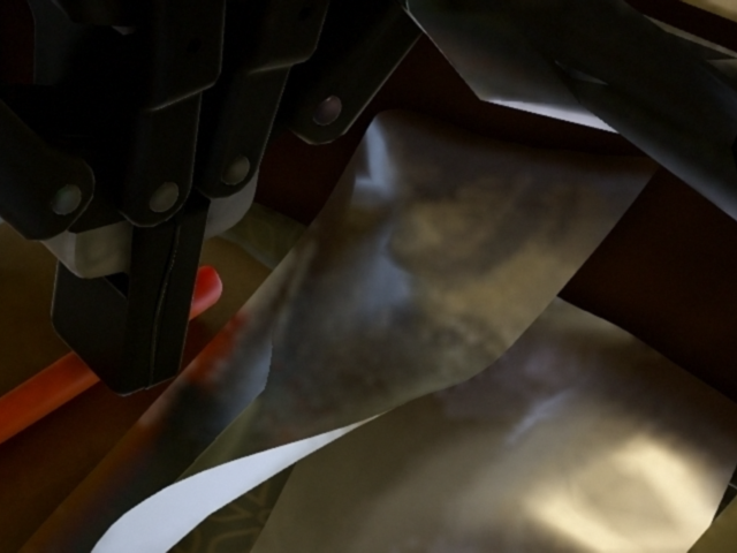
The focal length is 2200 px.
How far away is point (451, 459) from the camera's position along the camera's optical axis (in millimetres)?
366

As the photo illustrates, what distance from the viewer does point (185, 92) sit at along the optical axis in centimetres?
30.3

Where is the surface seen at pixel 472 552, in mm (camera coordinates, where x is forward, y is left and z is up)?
(348, -16, -44)

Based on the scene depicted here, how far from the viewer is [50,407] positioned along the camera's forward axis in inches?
14.09

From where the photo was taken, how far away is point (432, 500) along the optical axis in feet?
1.173

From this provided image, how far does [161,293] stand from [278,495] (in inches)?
1.94

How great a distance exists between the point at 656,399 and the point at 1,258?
0.123 metres

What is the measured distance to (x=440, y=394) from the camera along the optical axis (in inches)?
15.02

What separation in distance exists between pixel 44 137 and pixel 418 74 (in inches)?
4.27

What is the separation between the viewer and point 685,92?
4.75 inches

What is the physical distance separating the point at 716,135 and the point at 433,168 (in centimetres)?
25.9

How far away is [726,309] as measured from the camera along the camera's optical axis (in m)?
0.379

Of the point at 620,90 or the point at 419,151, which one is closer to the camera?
the point at 620,90

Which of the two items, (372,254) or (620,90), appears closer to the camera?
(620,90)

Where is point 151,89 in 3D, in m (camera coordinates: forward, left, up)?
(0.299, 0.030, 0.026)

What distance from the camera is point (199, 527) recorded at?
14.18 inches

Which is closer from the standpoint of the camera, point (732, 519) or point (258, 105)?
point (732, 519)

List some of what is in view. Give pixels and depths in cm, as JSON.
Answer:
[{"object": "orange spoon", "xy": [1, 417], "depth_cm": 34.7}]
